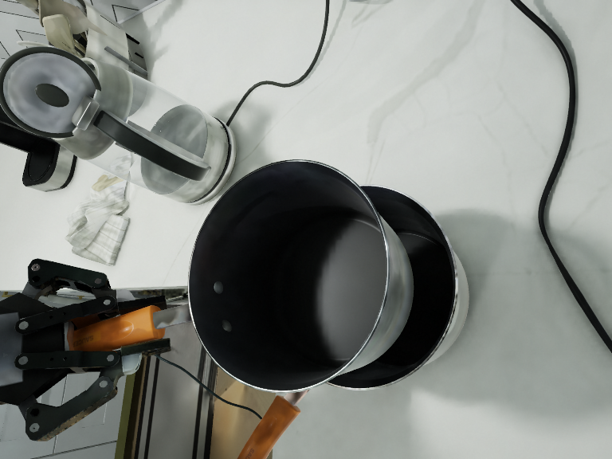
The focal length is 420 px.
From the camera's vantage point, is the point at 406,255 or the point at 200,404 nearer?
the point at 406,255

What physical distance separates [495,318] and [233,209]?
29.8 centimetres

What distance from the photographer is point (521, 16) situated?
50.3cm

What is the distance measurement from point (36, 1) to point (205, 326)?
733 mm

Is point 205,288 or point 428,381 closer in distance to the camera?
point 205,288

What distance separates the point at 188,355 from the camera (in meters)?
1.87

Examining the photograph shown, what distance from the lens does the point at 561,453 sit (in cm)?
39.0

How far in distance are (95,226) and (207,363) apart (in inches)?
44.84

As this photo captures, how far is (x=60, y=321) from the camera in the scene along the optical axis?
31.8 cm

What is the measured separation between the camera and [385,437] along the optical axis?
0.47 metres

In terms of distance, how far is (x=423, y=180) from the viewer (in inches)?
20.49

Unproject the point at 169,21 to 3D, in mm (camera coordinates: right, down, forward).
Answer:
(-293, -445, 900)

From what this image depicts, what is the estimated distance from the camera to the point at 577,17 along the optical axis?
46.9 cm

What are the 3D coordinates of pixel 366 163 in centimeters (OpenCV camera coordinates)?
(8.1, -8.9, 56.8)

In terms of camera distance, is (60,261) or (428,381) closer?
(428,381)

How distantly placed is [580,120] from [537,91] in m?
0.06

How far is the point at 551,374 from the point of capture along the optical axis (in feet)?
1.34
